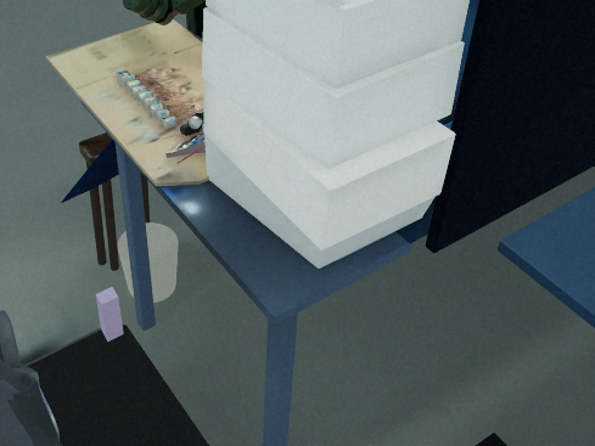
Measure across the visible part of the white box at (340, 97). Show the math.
Real span: about 41.3 cm
Opposite edges: (205, 79), (451, 112)
Apparent span = sqrt((451 - 205)^2 + (112 - 79)^2) = 248 px
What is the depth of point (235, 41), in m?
1.309
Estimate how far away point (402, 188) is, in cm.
129.8
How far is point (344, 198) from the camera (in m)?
1.227
